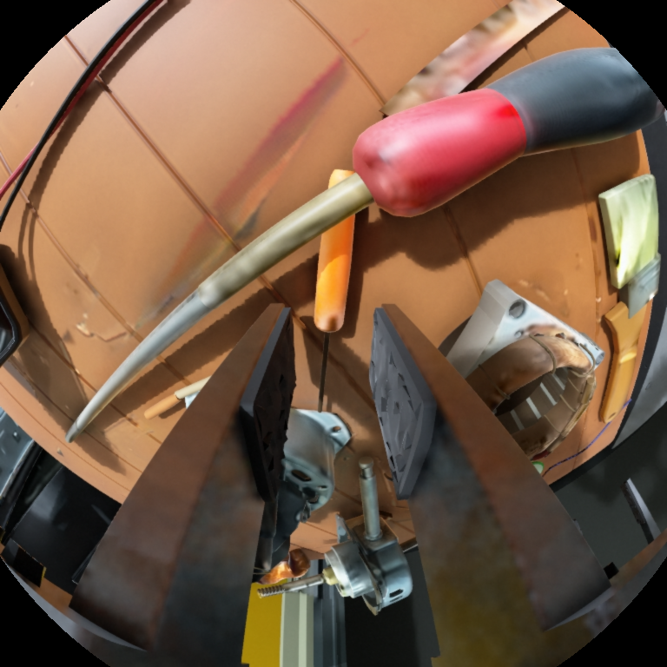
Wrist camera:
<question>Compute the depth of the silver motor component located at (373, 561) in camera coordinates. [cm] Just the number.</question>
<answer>12.3</answer>
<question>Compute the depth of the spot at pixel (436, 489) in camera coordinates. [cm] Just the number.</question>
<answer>3.2</answer>
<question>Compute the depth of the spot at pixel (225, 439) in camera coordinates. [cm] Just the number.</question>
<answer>2.9</answer>
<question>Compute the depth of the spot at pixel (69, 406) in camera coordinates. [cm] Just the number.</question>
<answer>11.2</answer>
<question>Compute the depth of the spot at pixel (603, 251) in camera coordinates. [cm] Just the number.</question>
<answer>7.2</answer>
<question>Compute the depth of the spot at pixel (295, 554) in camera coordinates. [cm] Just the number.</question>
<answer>21.9</answer>
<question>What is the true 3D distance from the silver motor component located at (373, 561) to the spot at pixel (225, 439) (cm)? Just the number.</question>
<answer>15.9</answer>
